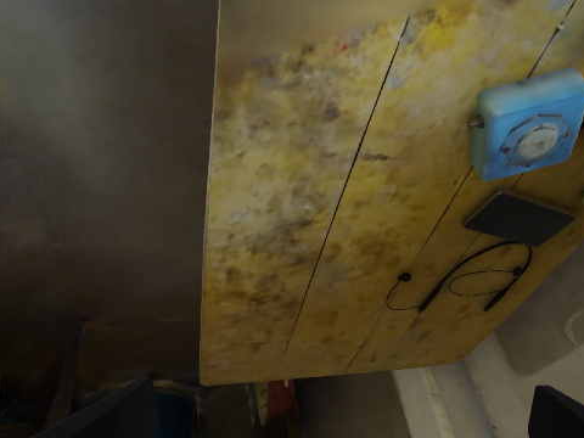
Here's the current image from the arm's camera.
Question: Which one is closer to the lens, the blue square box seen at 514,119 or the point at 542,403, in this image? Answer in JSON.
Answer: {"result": "point at 542,403"}

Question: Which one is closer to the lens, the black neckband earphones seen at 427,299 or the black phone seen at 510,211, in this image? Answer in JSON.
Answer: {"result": "black phone"}

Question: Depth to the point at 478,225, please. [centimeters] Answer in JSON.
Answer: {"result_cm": 61.8}

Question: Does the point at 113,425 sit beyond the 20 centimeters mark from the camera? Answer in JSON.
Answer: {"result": false}

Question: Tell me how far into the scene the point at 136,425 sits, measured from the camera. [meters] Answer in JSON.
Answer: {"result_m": 0.104}

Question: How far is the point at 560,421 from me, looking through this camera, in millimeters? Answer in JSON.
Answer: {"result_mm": 91}

